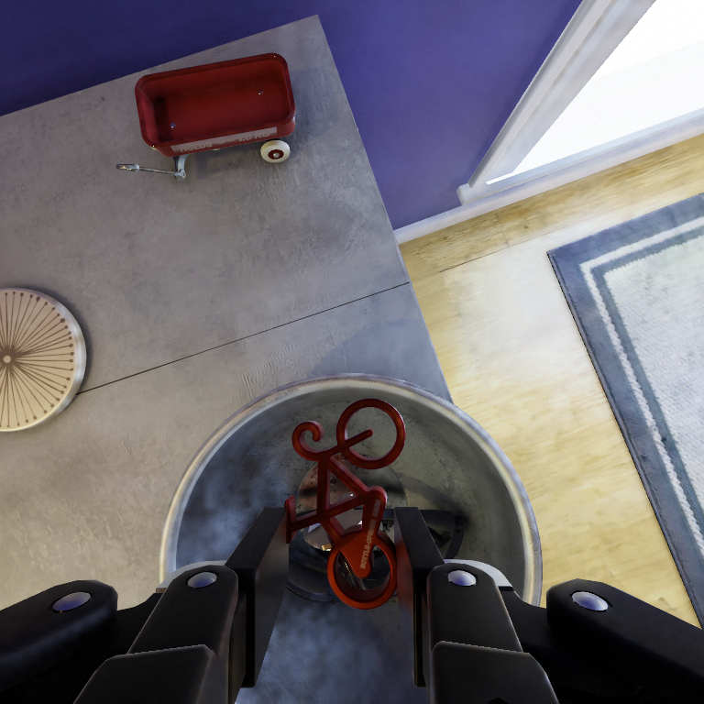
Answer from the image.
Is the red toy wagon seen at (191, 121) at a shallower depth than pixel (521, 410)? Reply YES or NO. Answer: YES
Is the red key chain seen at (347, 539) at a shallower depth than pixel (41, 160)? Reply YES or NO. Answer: YES
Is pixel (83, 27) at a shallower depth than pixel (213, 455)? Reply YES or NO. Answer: NO
